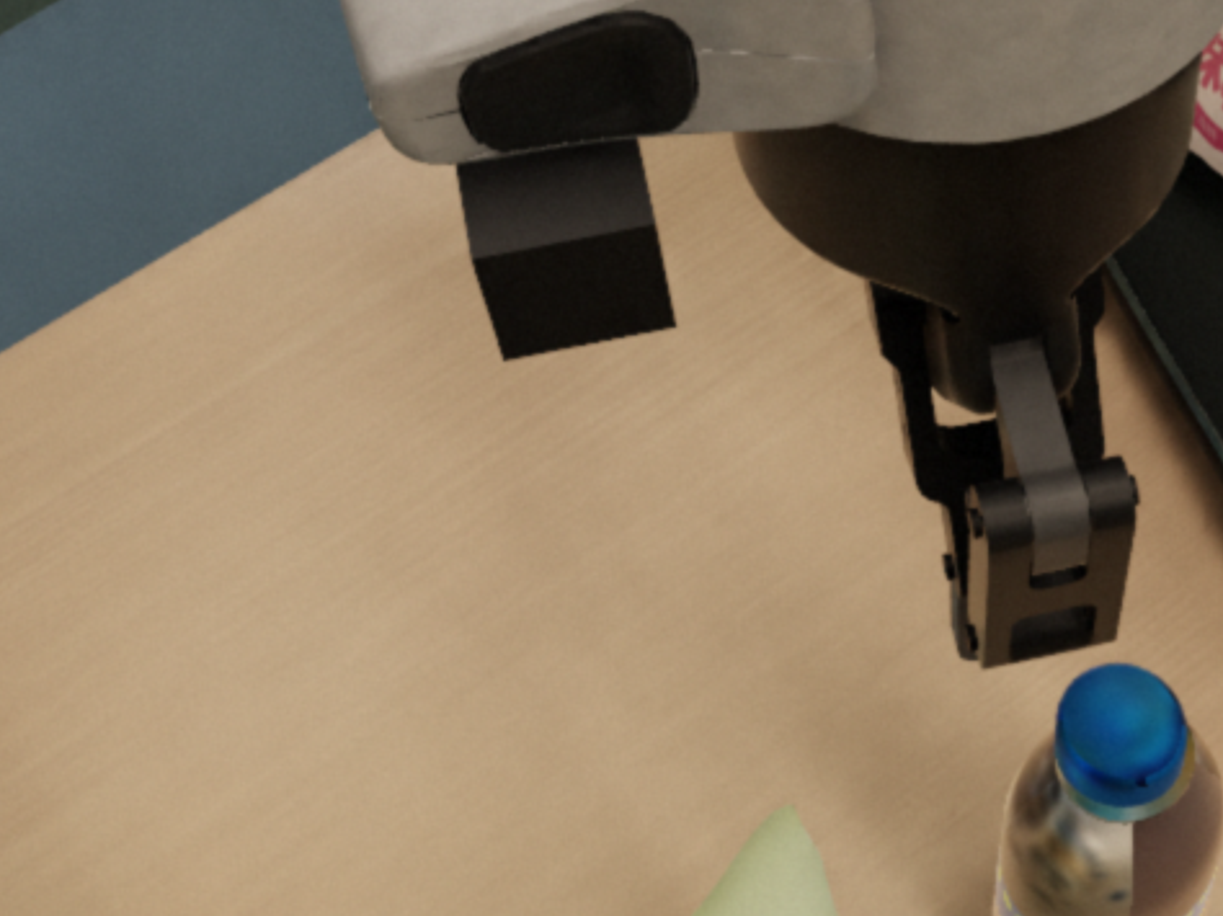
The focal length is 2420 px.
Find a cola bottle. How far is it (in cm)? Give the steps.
Location: (1095, 868)
Edges: (998, 860), (1212, 887)
Apparent span = √((1212 - 998)² + (887 - 860)²) = 216 px
True span ≈ 5.5 cm
Depth = focal length × true span / apparent span = 2420 × 5.5 / 216 = 61.6 cm
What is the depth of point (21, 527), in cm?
76.6
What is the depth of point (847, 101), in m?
0.320
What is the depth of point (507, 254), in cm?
32.3
